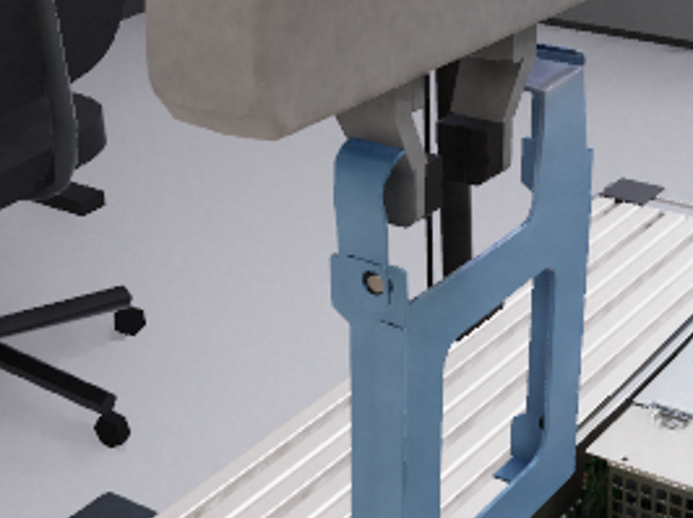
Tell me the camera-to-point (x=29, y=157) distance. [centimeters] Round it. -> approximately 233 cm
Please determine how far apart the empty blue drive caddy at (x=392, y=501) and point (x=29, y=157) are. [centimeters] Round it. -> approximately 195 cm
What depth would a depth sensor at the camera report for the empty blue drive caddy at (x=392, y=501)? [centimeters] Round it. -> approximately 45 cm
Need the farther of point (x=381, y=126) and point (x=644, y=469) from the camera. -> point (x=644, y=469)
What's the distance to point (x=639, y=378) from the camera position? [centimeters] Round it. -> approximately 68 cm
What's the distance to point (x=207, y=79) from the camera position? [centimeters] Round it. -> approximately 35 cm
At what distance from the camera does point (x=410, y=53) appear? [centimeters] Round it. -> approximately 39 cm
